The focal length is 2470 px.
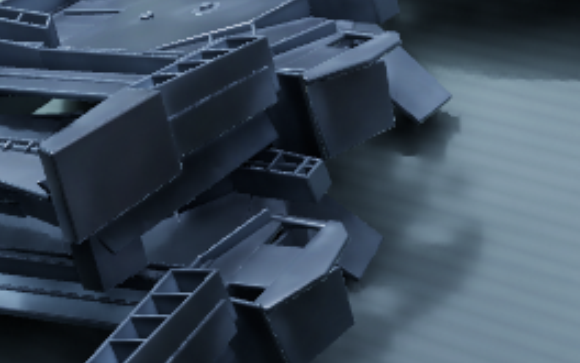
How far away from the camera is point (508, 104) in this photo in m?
0.765

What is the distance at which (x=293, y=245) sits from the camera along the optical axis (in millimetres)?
691

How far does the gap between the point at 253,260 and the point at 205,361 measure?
41 mm

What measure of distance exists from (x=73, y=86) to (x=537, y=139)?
14.2cm

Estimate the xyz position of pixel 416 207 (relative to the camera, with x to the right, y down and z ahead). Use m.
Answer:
(0.038, 0.008, 0.741)

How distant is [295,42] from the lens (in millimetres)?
724

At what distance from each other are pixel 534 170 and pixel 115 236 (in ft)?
0.458

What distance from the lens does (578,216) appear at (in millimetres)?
713

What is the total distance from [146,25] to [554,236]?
0.513 ft

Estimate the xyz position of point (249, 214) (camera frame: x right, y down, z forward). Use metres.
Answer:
(-0.011, 0.009, 0.695)

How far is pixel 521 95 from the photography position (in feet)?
2.515

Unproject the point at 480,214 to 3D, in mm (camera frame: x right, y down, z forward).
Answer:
(56, 10, 729)

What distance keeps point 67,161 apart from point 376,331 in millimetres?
112

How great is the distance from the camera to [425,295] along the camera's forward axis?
70.9 cm

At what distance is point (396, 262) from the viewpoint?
0.725 meters

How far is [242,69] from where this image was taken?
0.685 metres

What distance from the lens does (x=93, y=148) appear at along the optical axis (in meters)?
0.651
